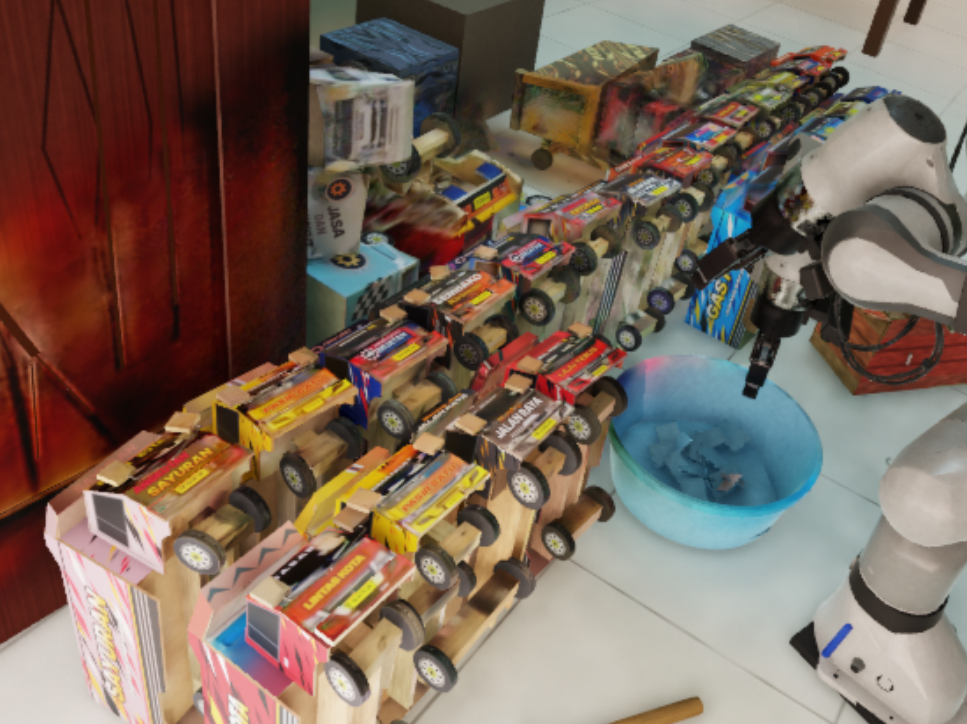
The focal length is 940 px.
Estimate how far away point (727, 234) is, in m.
1.644
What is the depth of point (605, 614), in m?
1.208
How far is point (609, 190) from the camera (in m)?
1.453
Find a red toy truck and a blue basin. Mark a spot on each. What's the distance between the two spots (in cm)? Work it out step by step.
Red toy truck: at (294, 668), depth ≈ 77.9 cm
Blue basin: at (735, 450), depth ≈ 144.2 cm
Gap in the image plane ≈ 45.8 cm
Depth gap = 144.2 - 77.9 = 66.3 cm
Straight-line distance = √(gap in the image plane² + depth gap²) = √(45.8² + 66.3²) = 80.6 cm
